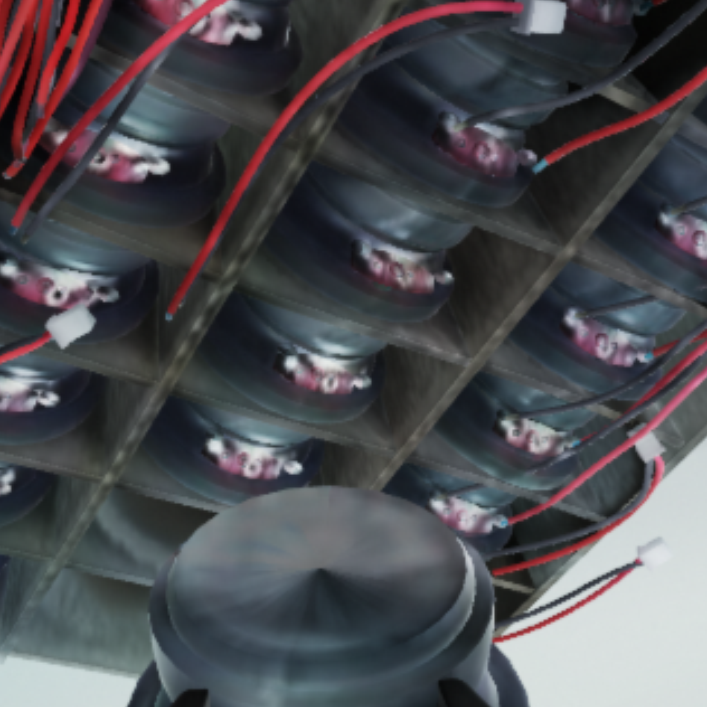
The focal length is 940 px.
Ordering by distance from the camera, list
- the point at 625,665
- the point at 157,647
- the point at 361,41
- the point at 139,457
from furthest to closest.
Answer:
the point at 625,665, the point at 139,457, the point at 361,41, the point at 157,647

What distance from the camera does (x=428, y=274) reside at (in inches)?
7.72

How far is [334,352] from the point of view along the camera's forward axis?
0.208 m

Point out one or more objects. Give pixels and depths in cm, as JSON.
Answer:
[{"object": "loudspeaker", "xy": [488, 423], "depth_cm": 23.6}]

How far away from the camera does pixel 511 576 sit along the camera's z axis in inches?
10.56

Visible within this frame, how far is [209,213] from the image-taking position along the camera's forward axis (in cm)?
19.7

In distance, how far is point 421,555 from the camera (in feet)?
0.409

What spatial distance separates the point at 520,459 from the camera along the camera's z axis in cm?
23.7

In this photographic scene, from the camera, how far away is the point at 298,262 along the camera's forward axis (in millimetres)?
191

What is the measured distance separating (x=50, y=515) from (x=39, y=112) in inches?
4.76

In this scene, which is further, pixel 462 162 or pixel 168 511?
pixel 168 511

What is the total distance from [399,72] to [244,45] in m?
0.032

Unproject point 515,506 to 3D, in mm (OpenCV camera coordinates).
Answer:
(48, 45, 287)

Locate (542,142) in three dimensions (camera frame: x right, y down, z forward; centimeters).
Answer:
(4.2, -4.7, 20.9)

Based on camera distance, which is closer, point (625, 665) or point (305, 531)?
point (305, 531)

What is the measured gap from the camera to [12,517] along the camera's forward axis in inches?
8.98

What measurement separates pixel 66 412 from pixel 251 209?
0.071 m

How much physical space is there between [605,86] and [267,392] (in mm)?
95
